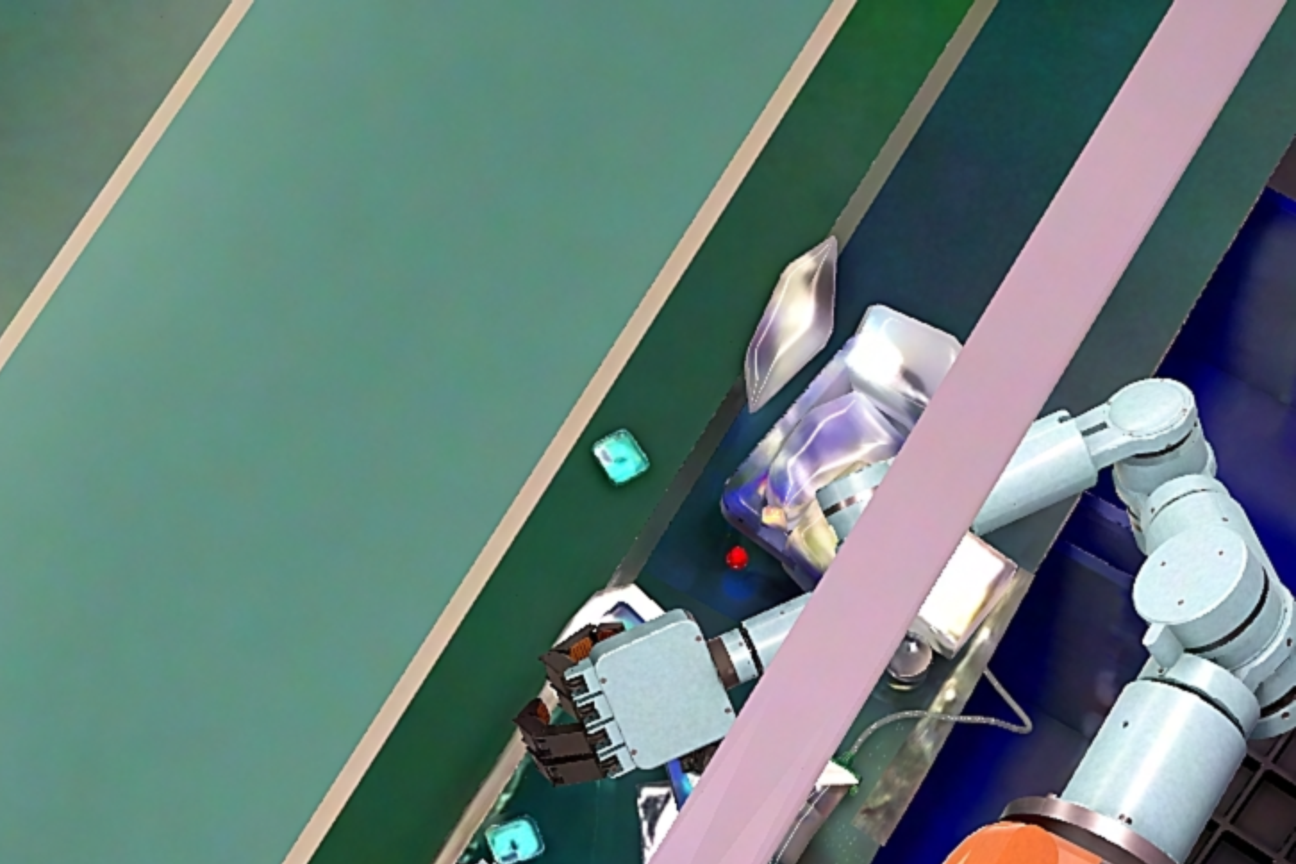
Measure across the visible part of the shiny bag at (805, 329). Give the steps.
Real size ≈ 6.1 cm
Endpoints: (764, 311), (828, 340)
Apparent size = √((828 − 764)² + (340 − 311)²) = 70 px
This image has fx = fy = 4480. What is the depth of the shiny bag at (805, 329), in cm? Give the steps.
Distance from the camera = focal length × real size ÷ apparent size = 4480 × 6.1 ÷ 70 = 390.4 cm
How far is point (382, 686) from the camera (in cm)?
333.0
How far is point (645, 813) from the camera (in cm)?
378.3
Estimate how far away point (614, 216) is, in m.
3.457
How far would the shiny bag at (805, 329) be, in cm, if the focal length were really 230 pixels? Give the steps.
Distance from the camera = focal length × real size ÷ apparent size = 230 × 6.1 ÷ 70 = 20.0 cm
